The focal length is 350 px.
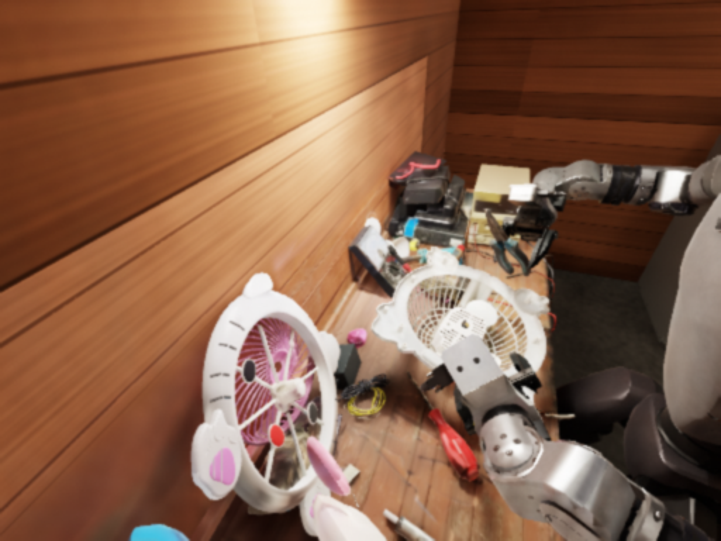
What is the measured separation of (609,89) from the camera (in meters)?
1.471

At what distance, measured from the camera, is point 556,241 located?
6.281 feet

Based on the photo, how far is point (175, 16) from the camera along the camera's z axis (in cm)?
28.6

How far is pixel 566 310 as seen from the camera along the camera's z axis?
1.735 m

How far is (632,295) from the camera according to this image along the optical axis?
5.932ft

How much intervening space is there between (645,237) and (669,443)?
166.6cm

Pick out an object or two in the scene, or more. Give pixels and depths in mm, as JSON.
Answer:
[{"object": "black analog multimeter", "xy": [368, 254], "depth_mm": 749}, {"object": "red screwdriver", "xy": [462, 457], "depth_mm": 481}, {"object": "long nose pliers", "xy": [500, 258], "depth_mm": 605}, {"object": "white fan housing", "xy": [395, 320], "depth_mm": 579}]

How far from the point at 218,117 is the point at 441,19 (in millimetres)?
1189

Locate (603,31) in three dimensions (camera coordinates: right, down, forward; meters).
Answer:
(0.948, -0.932, 1.377)

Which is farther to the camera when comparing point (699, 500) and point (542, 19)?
point (542, 19)

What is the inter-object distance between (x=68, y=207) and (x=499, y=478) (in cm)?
37.1

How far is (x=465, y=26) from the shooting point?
1519 mm

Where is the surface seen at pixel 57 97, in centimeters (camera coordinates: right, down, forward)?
(-19.0, -10.8, 22.1)

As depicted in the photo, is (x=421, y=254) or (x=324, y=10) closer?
(x=324, y=10)

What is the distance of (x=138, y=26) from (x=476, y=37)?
1.656 metres

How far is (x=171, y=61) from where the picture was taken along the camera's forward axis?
28.9 centimetres

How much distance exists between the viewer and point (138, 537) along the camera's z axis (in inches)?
9.72

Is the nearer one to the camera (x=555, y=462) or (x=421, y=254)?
(x=555, y=462)
